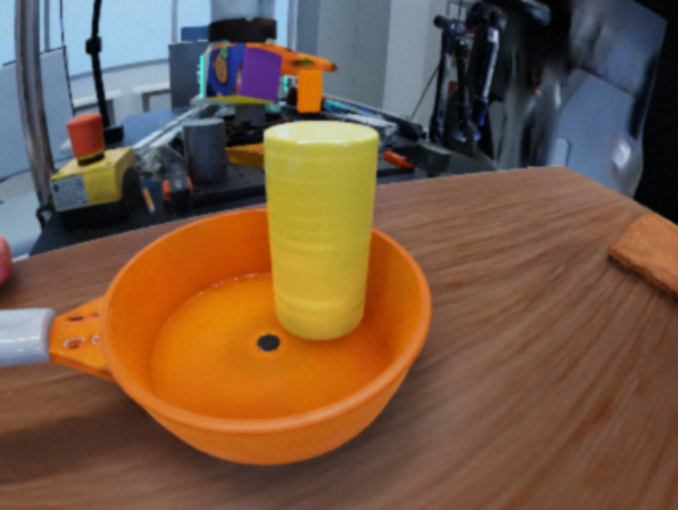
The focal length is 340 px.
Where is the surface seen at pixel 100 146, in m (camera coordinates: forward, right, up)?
(0.252, -0.226, 0.101)

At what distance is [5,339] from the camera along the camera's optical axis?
4.8cm

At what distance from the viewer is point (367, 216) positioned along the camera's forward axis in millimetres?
86

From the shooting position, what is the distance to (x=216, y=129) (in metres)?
0.292

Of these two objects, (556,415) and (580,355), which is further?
(580,355)

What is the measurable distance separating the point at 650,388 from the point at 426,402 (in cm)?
9.7

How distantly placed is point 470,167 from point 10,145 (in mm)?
1515

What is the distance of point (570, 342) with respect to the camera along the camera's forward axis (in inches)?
4.30

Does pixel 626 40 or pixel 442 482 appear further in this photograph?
pixel 626 40

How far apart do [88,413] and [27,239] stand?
3.262ft

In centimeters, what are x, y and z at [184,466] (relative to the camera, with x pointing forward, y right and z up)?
(6.8, -3.9, -5.4)

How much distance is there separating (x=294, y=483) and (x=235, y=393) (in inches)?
1.15

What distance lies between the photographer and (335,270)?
88 mm

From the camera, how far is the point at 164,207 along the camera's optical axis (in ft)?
0.938

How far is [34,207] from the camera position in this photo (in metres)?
0.803

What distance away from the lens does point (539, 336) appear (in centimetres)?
11.3

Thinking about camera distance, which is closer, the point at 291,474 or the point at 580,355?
the point at 291,474
